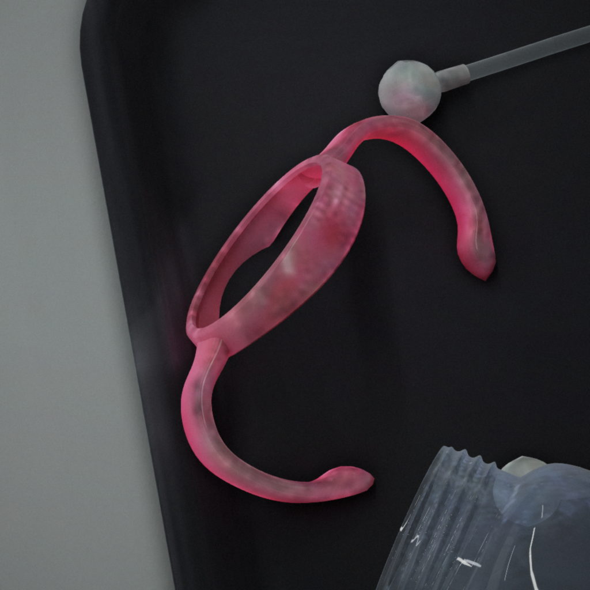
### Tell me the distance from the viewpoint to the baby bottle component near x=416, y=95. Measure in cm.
65.2

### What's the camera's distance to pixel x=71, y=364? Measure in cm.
63.7

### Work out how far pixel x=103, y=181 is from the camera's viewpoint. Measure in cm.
63.9

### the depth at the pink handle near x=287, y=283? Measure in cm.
58.8

